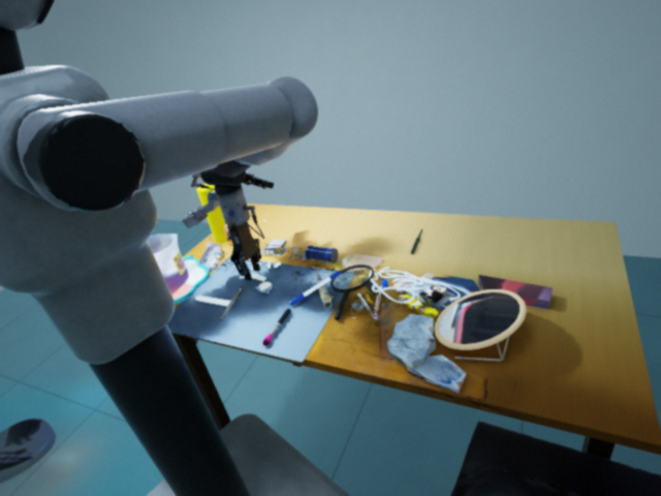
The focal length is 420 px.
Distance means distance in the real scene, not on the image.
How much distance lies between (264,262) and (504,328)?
24.13 inches

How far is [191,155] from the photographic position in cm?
43.9

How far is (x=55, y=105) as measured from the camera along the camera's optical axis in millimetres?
388

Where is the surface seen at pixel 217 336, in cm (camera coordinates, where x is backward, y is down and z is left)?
(-87.6, 18.3, 23.5)

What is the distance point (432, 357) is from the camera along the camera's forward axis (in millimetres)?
732

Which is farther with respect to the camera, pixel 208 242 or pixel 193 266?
pixel 208 242

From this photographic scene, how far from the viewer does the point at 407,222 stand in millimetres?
1147

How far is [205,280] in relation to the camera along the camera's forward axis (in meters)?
1.06

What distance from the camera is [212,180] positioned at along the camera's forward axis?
87.4 centimetres

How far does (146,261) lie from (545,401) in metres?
0.62

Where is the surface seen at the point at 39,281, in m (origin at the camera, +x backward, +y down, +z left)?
(-0.475, 0.038, 0.327)

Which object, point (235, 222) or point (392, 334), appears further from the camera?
point (235, 222)

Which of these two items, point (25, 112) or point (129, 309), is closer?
point (25, 112)

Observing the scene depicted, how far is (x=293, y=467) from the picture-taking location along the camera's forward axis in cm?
109.9

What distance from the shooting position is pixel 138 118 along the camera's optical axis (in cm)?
39.3

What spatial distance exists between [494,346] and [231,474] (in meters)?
0.61

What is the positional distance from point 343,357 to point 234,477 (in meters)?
0.40
